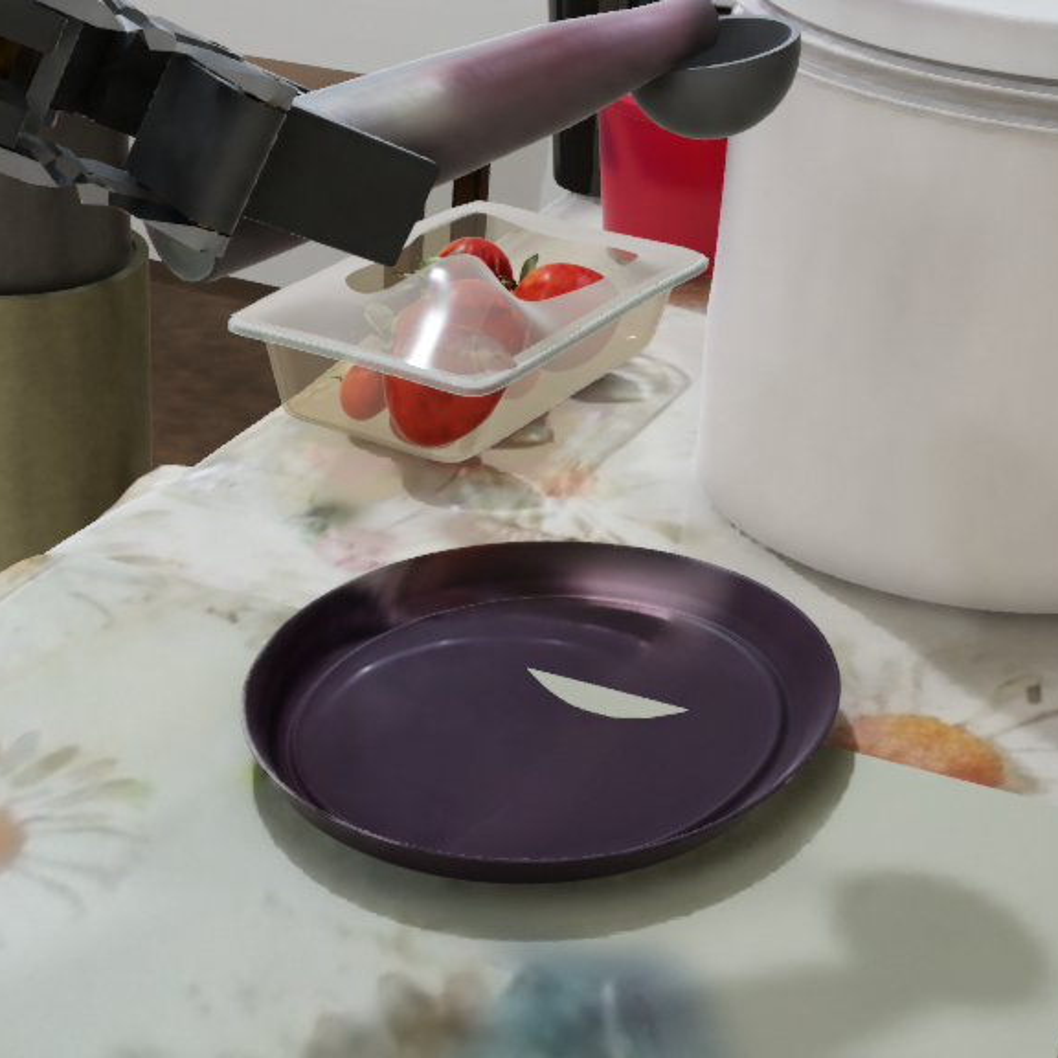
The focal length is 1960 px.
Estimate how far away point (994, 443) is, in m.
0.564
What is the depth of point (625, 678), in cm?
54.8
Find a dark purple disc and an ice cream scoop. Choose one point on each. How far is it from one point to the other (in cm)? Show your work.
Dark purple disc: pixel (445, 686), depth ≈ 54.1 cm
Ice cream scoop: pixel (526, 68), depth ≈ 42.3 cm
Gap across the image ≈ 14.3 cm
Depth gap = 54.1 - 42.3 = 11.8 cm
Total distance = √(gap across the image² + depth gap²) = √(14.3² + 11.8²) = 18.5 cm
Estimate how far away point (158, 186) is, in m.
0.357
